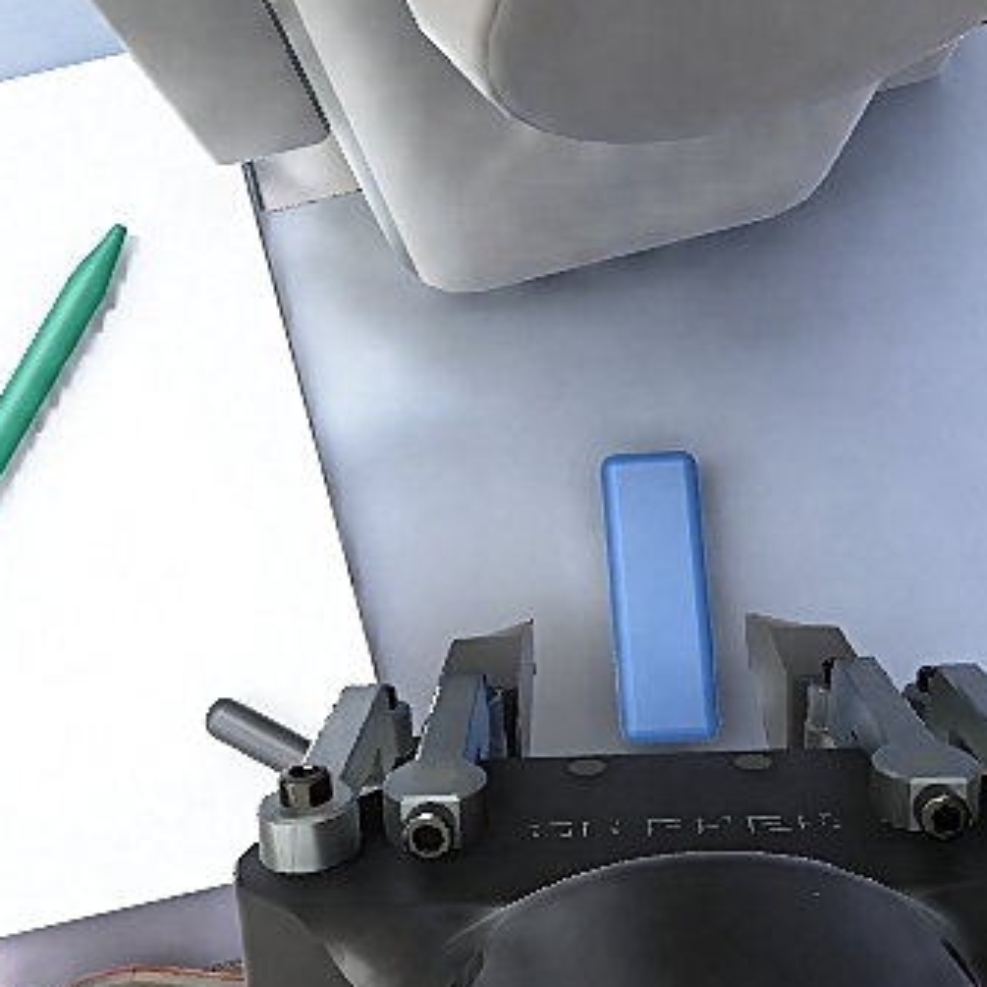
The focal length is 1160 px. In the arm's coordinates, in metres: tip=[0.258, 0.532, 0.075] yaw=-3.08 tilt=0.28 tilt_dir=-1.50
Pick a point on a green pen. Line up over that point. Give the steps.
Green pen: at (27, 381)
Where the gripper would land: (631, 630)
Offset right in the picture ≈ -0.138 m
Offset up in the picture ≈ 0.062 m
Picture right, in the arm's axes = (cos(yaw), sin(yaw)) = (cos(-3.08), sin(-3.08)) = (-0.998, -0.062)
Picture up, in the arm's axes = (-sin(yaw), cos(yaw)) = (0.062, -0.998)
Move = offset right · picture right + offset up · picture up = -0.138 · (-0.998, -0.062) + 0.062 · (0.062, -0.998) = (0.142, -0.053) m
Goal = tip + move = (0.258, 0.532) + (0.142, -0.053) = (0.400, 0.479) m
Distance to move = √(0.142² + (-0.053)²) = 0.152 m
Lined up to begin with (within 0.02 m)? 0.152 ≥ 0.02, so no
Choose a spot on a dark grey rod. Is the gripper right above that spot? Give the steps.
Dark grey rod: at (225, 717)
Where the gripper would land: (631, 630)
Offset right in the picture ≈ -0.092 m
Offset up in the picture ≈ -0.016 m
Picture right, in the arm's axes = (cos(yaw), sin(yaw)) = (cos(-3.08), sin(-3.08)) = (-0.998, -0.062)
Picture up, in the arm's axes = (-sin(yaw), cos(yaw)) = (0.062, -0.998)
Move = offset right · picture right + offset up · picture up = -0.092 · (-0.998, -0.062) + (-0.016) · (0.062, -0.998) = (0.091, 0.022) m
Goal = tip + move = (0.258, 0.532) + (0.091, 0.022) = (0.349, 0.554) m
Distance to move = √(0.091² + 0.022²) = 0.094 m
Lined up (within 0.02 m)? 0.094 ≥ 0.02, so no
